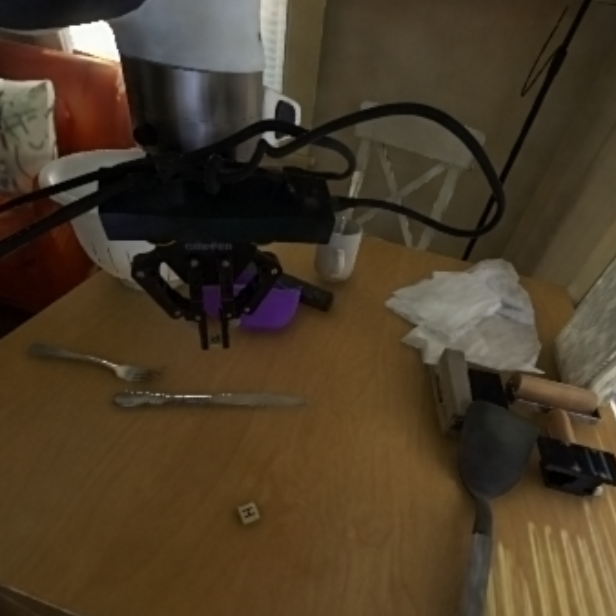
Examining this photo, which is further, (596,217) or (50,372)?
(596,217)

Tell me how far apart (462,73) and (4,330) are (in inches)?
80.56

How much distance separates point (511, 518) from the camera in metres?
0.382

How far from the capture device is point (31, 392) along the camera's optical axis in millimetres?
445

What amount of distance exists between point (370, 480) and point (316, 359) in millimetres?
218

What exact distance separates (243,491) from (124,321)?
35.5 cm

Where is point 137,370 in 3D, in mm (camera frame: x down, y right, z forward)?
(103, -238, 499)

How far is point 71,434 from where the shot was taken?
15.76 inches

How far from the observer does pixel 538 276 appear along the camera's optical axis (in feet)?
4.086

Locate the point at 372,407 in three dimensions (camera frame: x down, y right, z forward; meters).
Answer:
(0.156, 0.091, 0.504)

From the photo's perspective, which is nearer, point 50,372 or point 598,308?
point 50,372

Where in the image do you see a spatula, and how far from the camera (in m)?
(505, 436), 0.446 m

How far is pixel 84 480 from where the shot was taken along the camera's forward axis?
0.354 metres

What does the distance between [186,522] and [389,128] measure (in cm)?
143.8

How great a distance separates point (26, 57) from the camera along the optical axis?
1767 millimetres

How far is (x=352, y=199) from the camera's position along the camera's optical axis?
27.2cm

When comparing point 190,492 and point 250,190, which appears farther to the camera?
point 190,492

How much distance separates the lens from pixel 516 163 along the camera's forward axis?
1.563 m
